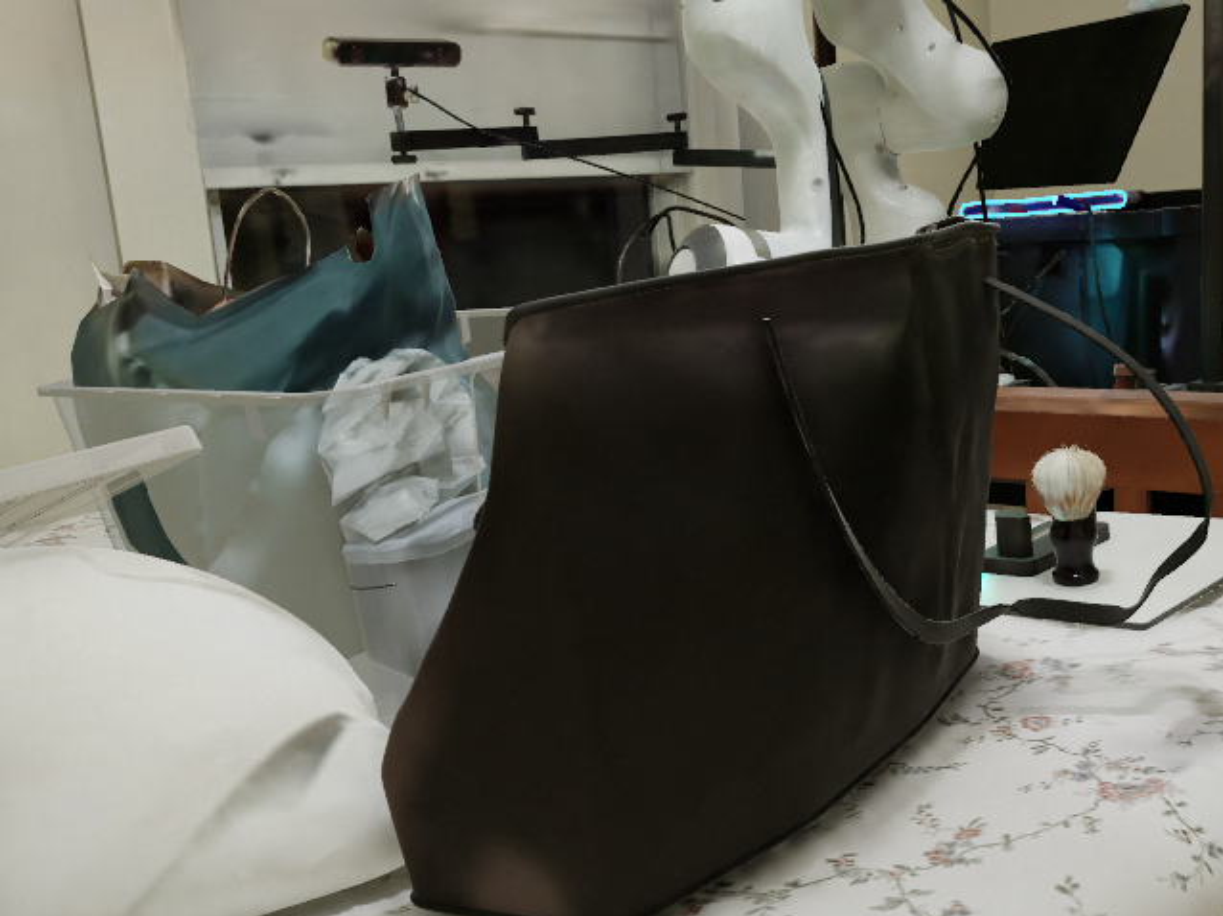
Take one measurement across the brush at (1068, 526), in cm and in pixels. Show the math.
Actual span: about 10.8 cm
Endpoints: (1068, 448), (1068, 585)
Apparent span = 585 - 448 = 137 px
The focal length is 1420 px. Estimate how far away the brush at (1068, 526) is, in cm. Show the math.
Depth = focal length * actual span / apparent span = 1420 * 10.8 / 137 = 111.9 cm
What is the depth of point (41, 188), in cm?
180.1
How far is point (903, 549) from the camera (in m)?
0.794
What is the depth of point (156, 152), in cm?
187.7
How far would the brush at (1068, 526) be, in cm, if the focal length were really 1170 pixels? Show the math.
Depth = focal length * actual span / apparent span = 1170 * 10.8 / 137 = 92.2 cm
